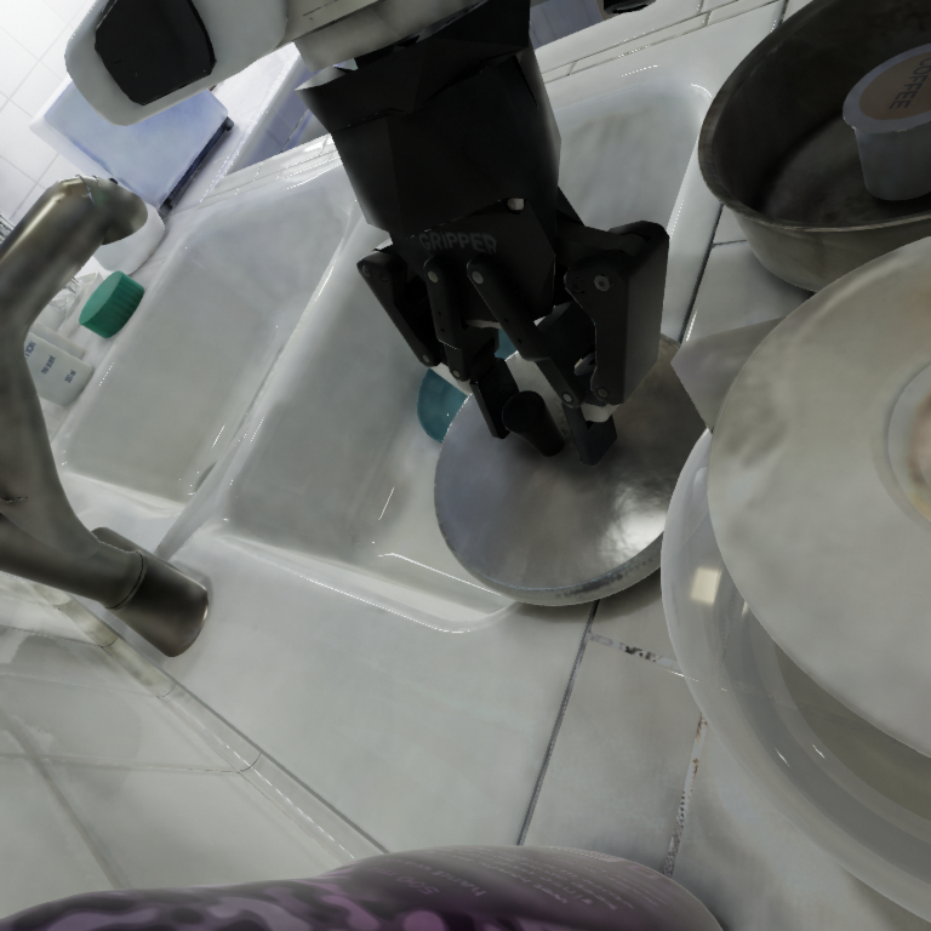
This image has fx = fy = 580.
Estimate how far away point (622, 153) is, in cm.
48.2
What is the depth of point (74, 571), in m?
0.45
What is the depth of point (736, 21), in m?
0.39
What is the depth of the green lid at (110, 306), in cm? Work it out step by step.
Real size ~ 9.7 cm
Edge pixels: (93, 332), (130, 277)
Apparent size = sqrt((130 - 93)**2 + (332 - 277)**2) = 66 px
Distance = focal length * real size / apparent size = 580 * 9.7 / 66 = 85.2 cm
